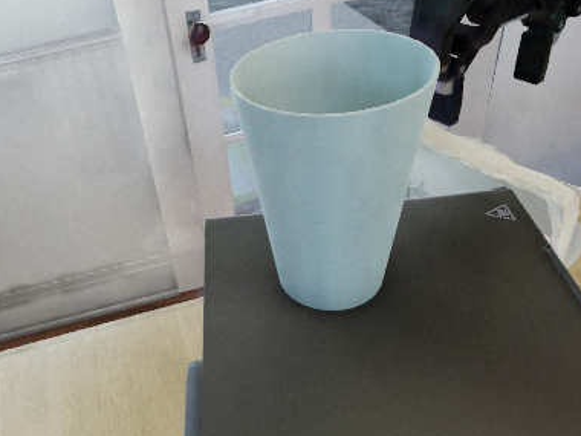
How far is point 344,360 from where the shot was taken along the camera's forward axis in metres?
0.295

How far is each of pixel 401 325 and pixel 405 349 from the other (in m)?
0.016

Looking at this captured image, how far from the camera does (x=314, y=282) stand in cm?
30.4

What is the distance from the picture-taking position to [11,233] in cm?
155.7

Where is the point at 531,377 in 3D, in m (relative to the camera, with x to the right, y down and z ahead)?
(0.109, 0.075, 0.287)

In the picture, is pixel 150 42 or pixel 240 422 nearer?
pixel 240 422

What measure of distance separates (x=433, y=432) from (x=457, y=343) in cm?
5.4

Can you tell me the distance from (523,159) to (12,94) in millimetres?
1673

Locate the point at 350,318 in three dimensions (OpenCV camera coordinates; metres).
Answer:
(0.030, 0.055, 0.317)

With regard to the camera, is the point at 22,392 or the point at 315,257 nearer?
the point at 315,257

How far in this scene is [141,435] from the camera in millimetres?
485

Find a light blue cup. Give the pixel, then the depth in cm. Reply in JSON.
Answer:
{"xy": [314, 118], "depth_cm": 23.0}

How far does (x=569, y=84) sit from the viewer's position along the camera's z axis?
6.559 feet

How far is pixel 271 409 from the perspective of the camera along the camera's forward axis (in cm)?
27.2

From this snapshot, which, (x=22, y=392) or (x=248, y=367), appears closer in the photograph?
(x=248, y=367)

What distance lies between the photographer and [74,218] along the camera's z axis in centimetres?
160.5

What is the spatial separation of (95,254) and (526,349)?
1582mm

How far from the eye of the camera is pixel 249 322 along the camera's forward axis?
31.6 cm
